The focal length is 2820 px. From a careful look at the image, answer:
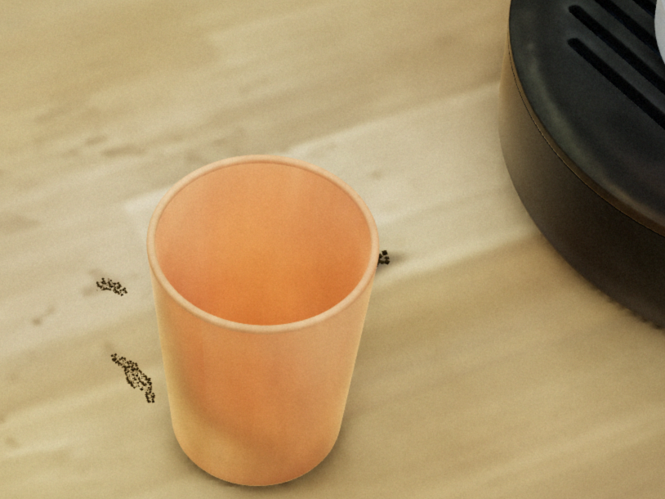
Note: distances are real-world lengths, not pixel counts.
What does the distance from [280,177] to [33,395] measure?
0.069 m

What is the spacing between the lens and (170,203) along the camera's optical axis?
0.502 meters

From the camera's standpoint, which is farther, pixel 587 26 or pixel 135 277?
pixel 587 26

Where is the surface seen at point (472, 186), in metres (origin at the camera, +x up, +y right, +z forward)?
(0.013, 0.029, 0.579)

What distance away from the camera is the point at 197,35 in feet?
1.979

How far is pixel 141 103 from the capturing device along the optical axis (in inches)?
23.21

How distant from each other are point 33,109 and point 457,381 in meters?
0.111

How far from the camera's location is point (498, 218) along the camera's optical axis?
573 millimetres

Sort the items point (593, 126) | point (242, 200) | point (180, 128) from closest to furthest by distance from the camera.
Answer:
point (242, 200), point (593, 126), point (180, 128)

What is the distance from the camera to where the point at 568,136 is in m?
0.548

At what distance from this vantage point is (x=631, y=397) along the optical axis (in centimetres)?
54.5

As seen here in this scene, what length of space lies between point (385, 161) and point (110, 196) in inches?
2.25

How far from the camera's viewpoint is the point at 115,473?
0.528m

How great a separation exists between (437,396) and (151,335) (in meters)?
0.057

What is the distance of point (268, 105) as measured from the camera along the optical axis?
59.1cm

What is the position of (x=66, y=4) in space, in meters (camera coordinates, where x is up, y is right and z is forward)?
(0.053, -0.057, 0.608)

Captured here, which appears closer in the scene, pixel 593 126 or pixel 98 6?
pixel 593 126
